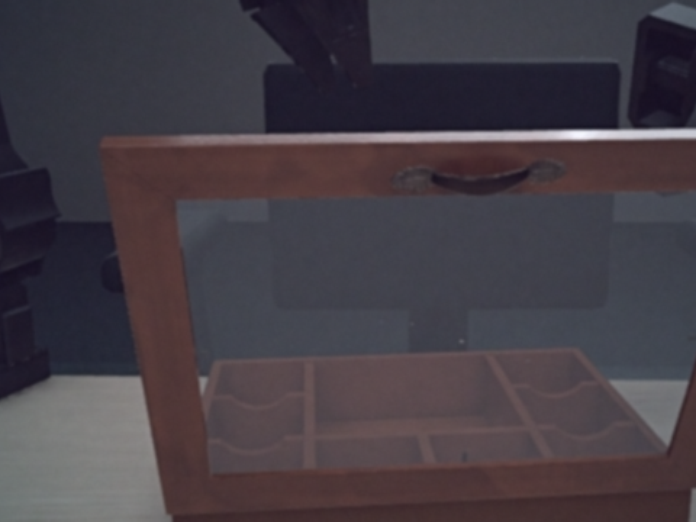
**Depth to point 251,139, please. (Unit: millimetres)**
305 mm.

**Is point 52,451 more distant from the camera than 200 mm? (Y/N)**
Y.

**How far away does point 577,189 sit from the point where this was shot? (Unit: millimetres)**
318 mm.

